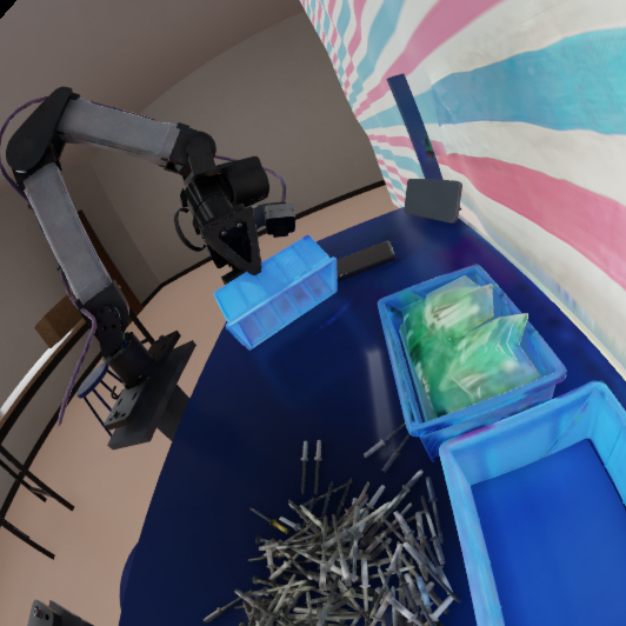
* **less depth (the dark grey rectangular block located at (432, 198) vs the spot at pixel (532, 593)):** The spot at pixel (532, 593)
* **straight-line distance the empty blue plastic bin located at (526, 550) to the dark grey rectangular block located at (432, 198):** 51.4 cm
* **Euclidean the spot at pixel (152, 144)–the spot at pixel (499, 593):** 56.2 cm
